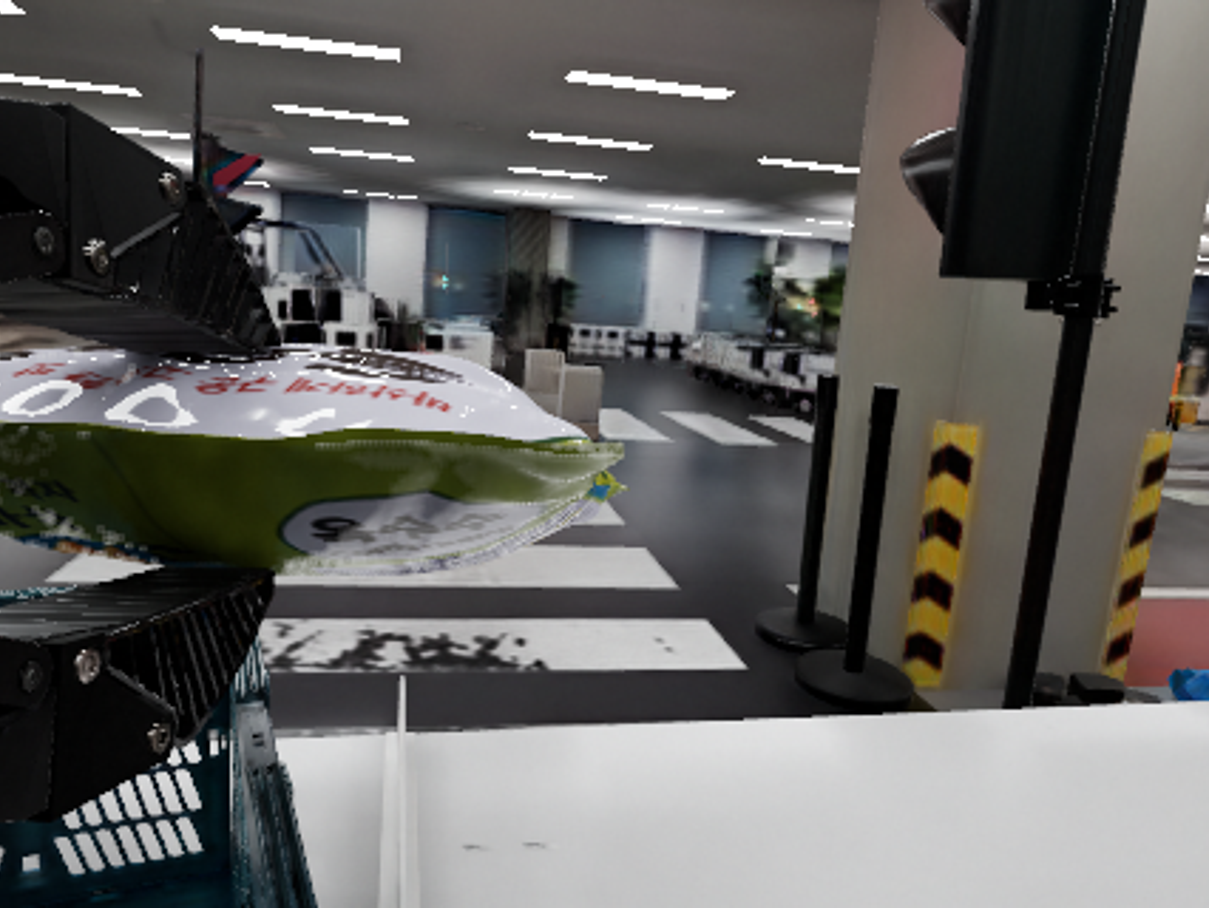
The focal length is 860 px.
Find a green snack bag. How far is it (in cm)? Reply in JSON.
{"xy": [242, 495], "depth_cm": 14.6}
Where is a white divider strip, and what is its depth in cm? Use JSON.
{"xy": [401, 818], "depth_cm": 45.5}
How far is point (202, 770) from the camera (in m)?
0.447
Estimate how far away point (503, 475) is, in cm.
14.0
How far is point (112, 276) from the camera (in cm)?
12.8
